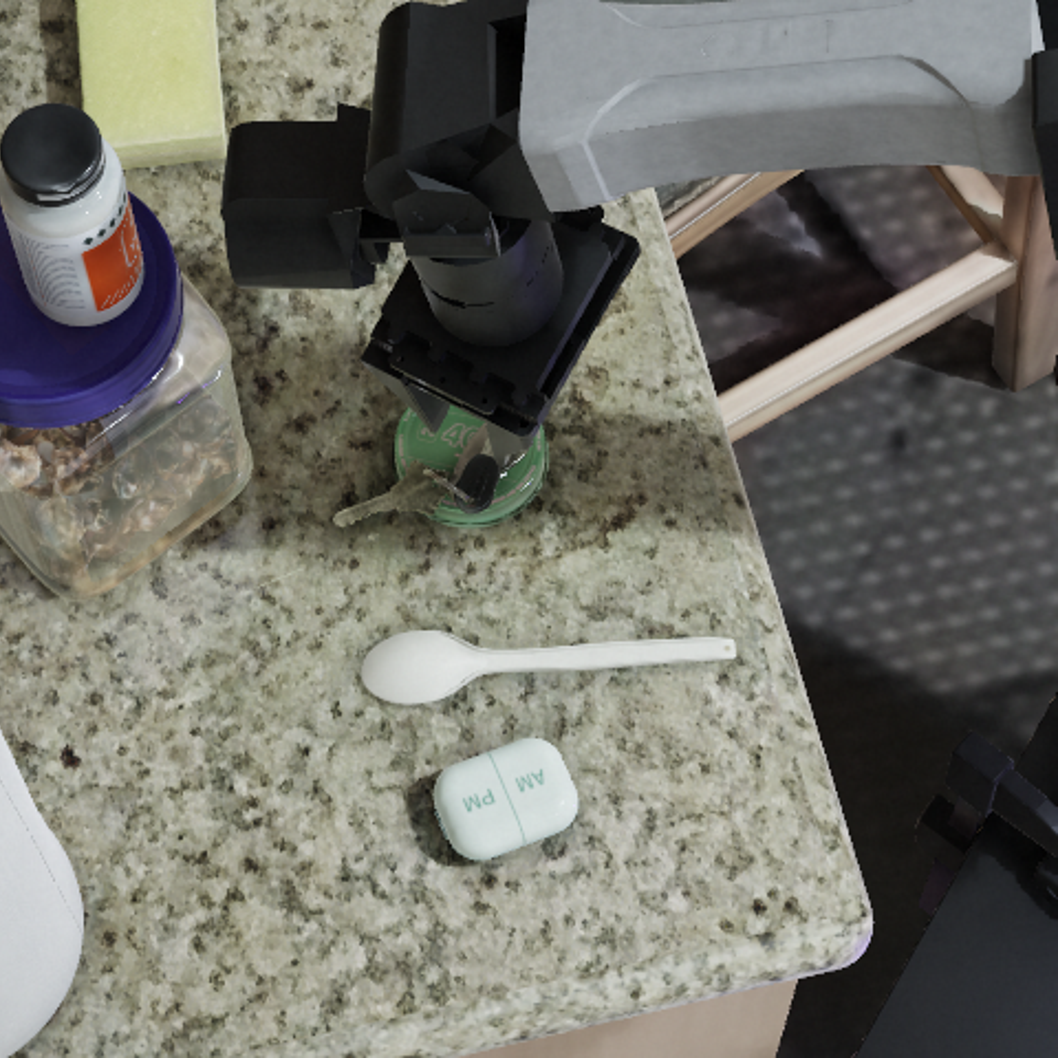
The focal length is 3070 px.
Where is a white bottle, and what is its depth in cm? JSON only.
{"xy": [71, 283], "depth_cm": 124.8}
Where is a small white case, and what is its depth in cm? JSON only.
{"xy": [499, 801], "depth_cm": 134.7}
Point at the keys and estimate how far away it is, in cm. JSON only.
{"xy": [474, 481], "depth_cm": 140.7}
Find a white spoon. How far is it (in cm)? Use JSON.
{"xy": [395, 675], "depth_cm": 138.6}
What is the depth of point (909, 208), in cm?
258.8
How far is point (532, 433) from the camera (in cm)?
127.7
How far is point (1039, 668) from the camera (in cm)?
241.2
